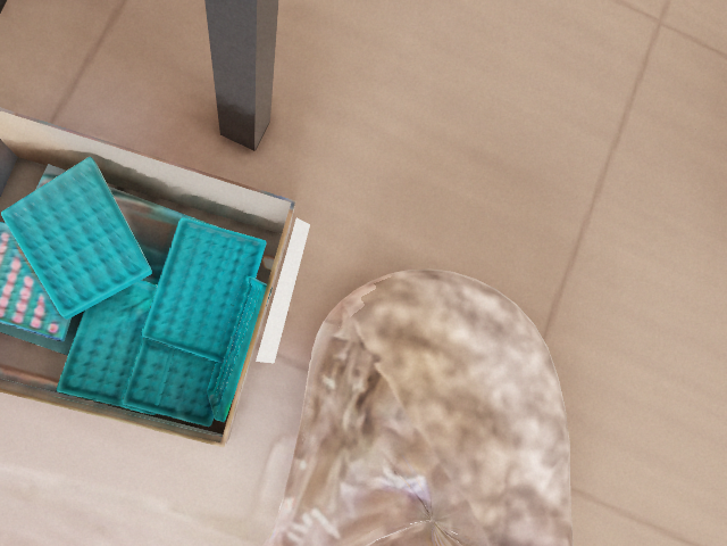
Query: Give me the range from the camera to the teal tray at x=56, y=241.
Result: 620 mm
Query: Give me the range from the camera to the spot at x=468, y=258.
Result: 793 mm
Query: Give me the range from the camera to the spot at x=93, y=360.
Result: 637 mm
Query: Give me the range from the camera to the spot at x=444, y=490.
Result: 593 mm
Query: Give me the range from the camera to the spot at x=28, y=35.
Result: 753 mm
